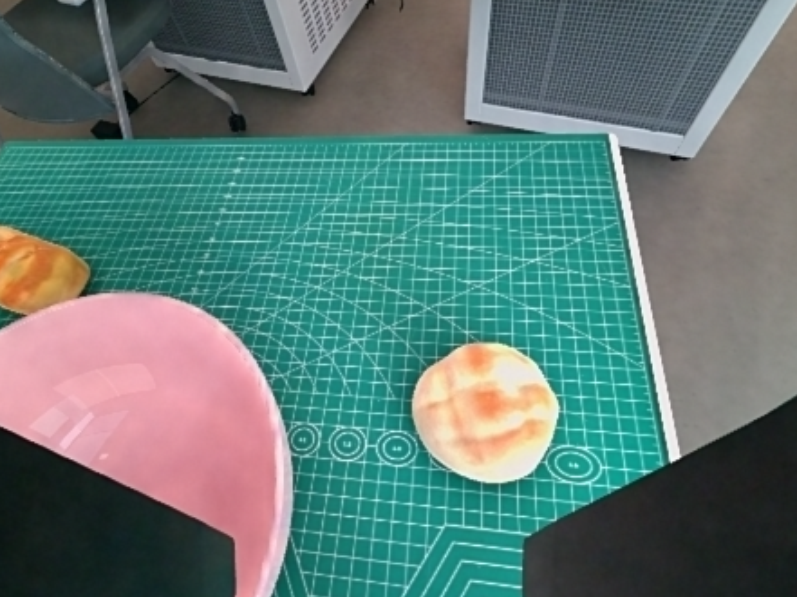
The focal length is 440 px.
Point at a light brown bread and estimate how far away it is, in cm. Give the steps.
Position in the image: (467, 429)
Opposite edges: (425, 371), (545, 450)
Apparent size = sqrt((545 - 425)^2 + (450 - 371)^2) = 144 px
Real size ≈ 7.4 cm
Depth = focal length * real size / apparent size = 440 * 7.4 / 144 = 22.6 cm
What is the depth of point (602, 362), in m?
0.28
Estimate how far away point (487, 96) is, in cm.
128.2
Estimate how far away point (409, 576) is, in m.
0.24
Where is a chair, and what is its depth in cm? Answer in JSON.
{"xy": [98, 4], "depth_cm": 93.7}
